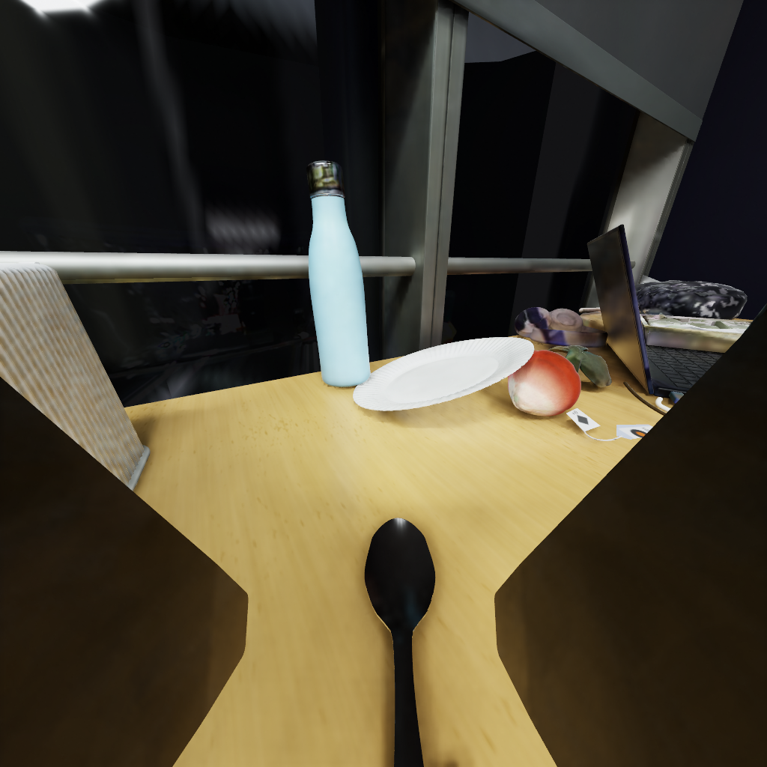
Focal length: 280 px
The round red produce seen at (x=534, y=389): how do the jaws need to move on all three axes to get there in cm?
Answer: Move the gripper 16.0 centimeters to the right, 7.9 centimeters up and 22.2 centimeters forward.
In this image, how far are the gripper's fingertips from the black spoon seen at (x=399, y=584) in cm?
Answer: The black spoon is 10.7 centimeters away.
what move, relative to the hand itself, reaches the white plate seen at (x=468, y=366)
Measure in cm.
Answer: It needs 11.3 centimeters to the right, 11.8 centimeters up and 29.0 centimeters forward.
Operator question: how far should I jog the arm left/right and up/down to center on the light blue bottle seen at (x=343, y=299) in cm?
Answer: 4.6 centimeters to the left and 19.4 centimeters up, roughly.
